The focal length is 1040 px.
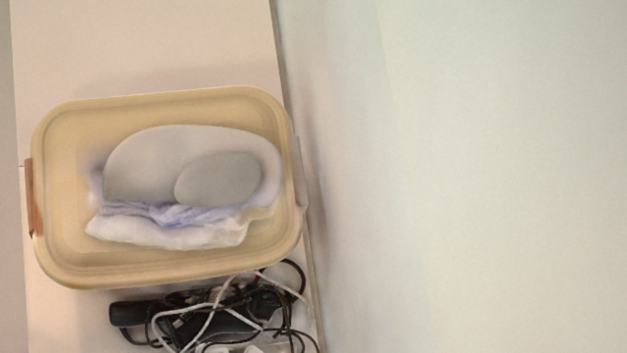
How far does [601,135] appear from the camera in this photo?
519mm

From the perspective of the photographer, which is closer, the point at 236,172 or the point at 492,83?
the point at 492,83

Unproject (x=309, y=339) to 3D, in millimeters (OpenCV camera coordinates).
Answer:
(-6, 231, 1469)

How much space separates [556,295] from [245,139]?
734mm

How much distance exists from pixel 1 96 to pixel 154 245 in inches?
53.24

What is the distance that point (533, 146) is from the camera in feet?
2.004

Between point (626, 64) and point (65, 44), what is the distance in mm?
1217

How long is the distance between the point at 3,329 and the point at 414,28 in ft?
5.579

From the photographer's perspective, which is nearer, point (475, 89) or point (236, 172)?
point (475, 89)

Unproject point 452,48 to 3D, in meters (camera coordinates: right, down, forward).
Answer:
(0.100, -0.092, 0.750)

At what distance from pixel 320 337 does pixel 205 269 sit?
27.7 centimetres

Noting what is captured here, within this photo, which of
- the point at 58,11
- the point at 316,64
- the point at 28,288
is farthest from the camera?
the point at 58,11

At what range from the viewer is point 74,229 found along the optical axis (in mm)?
1269

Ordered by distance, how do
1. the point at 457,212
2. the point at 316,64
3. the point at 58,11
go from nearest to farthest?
1. the point at 457,212
2. the point at 316,64
3. the point at 58,11

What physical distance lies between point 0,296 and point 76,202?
1.139m

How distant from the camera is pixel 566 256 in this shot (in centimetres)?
57.7

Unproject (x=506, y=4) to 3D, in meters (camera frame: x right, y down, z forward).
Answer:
(0.118, -0.105, 0.631)

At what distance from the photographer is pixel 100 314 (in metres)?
1.447

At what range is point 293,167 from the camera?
1.342 m

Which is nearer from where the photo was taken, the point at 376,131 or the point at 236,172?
the point at 376,131

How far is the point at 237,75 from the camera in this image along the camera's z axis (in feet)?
5.213

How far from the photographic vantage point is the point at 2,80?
2.481 meters

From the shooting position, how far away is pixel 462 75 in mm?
731
